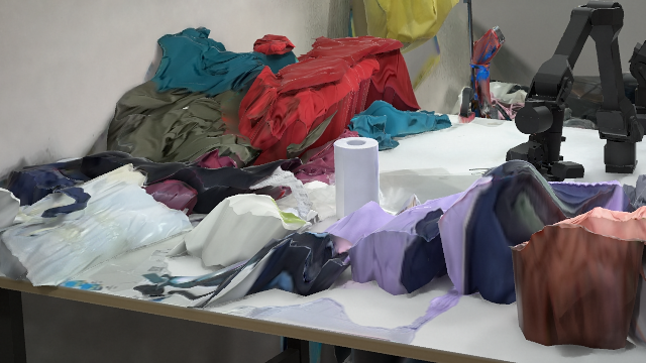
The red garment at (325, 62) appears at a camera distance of 5.0 m.
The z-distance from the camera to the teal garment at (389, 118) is 5.1 m.
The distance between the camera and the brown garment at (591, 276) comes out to 3.7 m.
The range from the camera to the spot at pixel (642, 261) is 3.7 m.
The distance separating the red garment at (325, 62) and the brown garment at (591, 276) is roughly 1.5 m.
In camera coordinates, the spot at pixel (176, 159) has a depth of 4.7 m.
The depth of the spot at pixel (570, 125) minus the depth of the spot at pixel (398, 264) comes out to 2.3 m.
